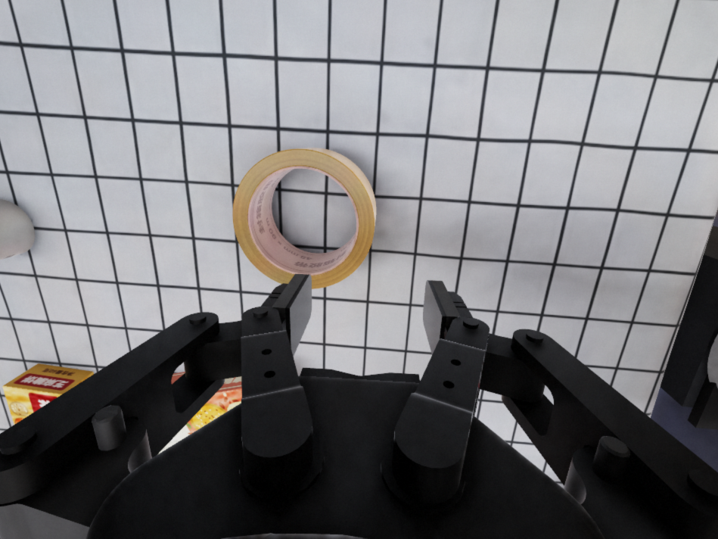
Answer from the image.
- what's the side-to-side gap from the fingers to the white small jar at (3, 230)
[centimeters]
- Left: 29.8 centimeters
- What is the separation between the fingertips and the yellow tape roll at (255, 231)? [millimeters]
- 121 millimeters
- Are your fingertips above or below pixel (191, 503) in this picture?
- Above
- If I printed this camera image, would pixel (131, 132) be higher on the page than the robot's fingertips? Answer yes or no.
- Yes
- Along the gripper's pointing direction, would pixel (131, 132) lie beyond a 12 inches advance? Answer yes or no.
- No
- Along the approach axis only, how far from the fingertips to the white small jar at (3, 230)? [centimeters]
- 10.8 centimeters
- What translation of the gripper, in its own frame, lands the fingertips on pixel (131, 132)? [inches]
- Left: 7.6 inches, then up: 3.1 inches, then forward: 5.1 inches
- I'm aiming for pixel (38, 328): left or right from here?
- Left
